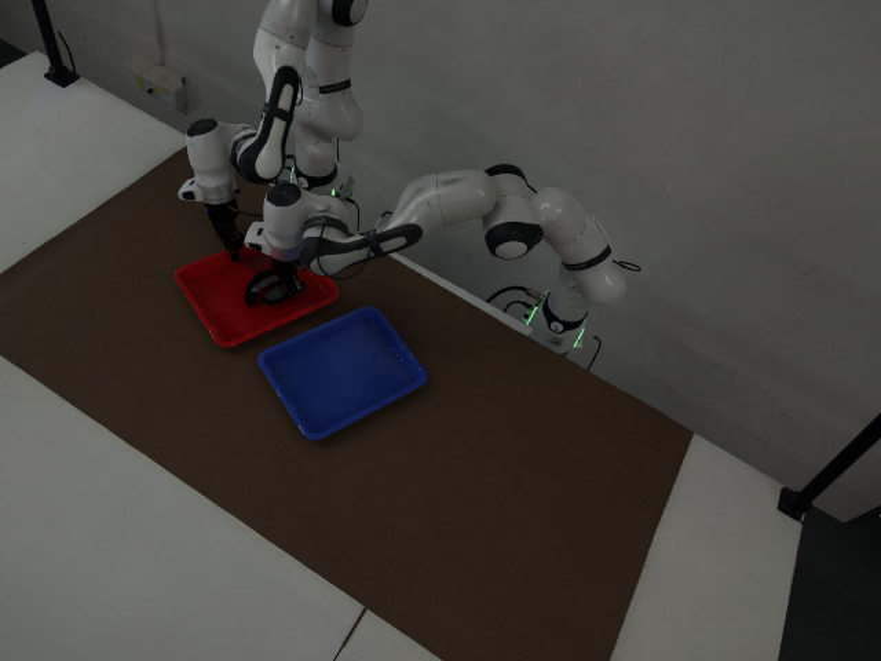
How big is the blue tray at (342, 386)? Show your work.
True size: about 33.1 cm
Edge pixels: (280, 401), (400, 338)
Size in the image = sqrt((400 - 280)^2 + (401 - 338)^2) = 136 px
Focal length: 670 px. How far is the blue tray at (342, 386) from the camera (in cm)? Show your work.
Depth = focal length * true size / size in the image = 670 * 33.1 / 136 = 163.1 cm
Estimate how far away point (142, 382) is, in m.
1.48
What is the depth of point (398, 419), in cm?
155.2
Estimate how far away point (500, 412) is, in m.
1.62
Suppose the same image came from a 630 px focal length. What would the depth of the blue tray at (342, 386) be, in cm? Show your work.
Depth = focal length * true size / size in the image = 630 * 33.1 / 136 = 153.3 cm
